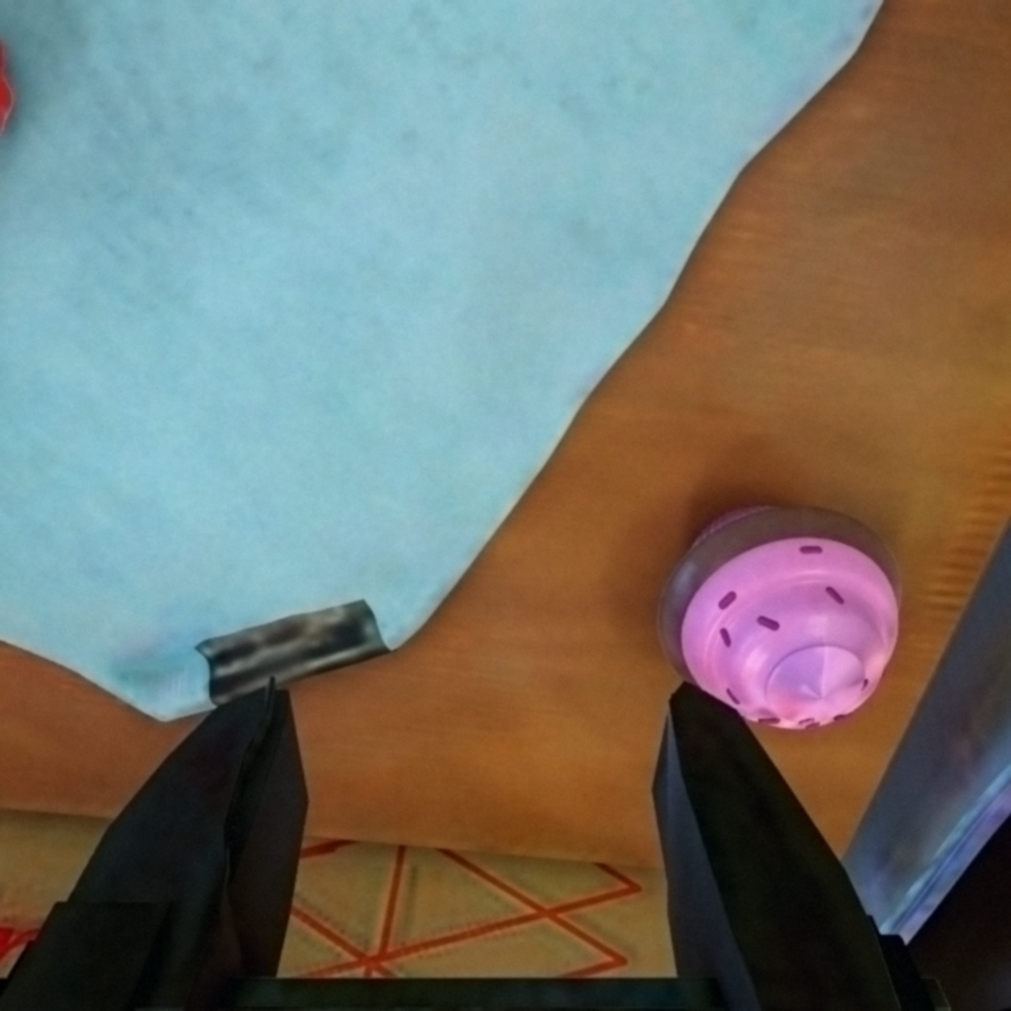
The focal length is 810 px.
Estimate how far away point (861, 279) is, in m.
0.171
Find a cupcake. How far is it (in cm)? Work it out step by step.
Location: (794, 619)
Edge pixels: (663, 589), (896, 636)
Size in the image = √((896 - 663)² + (636 - 589)²) = 238 px
Real size ≈ 4.8 cm
Depth = focal length · real size / size in the image = 810 · 4.8 / 238 = 16.3 cm
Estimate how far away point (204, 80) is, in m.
0.149
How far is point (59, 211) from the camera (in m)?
0.159
